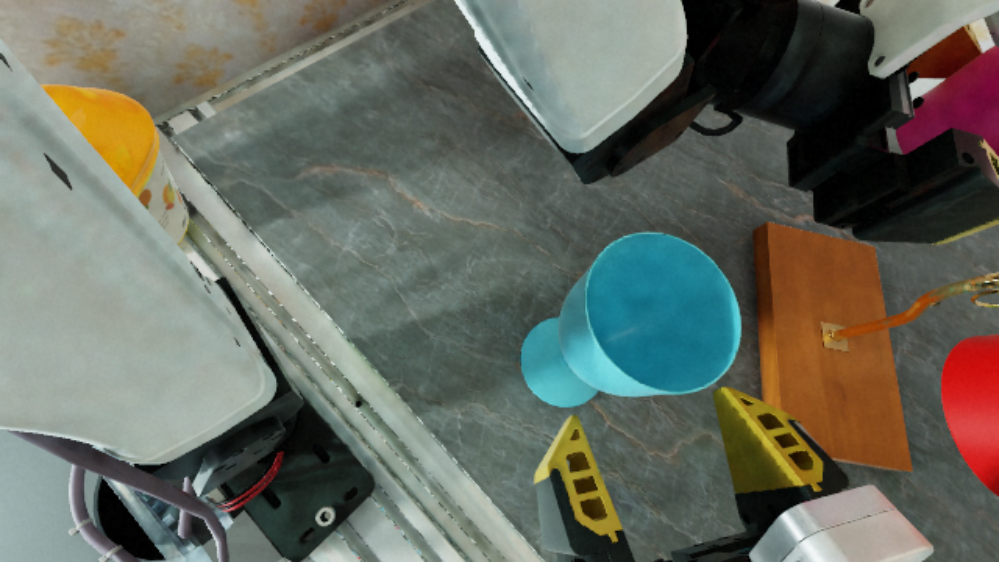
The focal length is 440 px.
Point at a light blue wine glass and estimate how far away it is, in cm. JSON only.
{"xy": [653, 341], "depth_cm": 28.6}
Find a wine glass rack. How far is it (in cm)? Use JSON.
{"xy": [854, 384], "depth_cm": 38.5}
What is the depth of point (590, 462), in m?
0.218
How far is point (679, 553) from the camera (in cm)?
23.7
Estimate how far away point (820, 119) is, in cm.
22.7
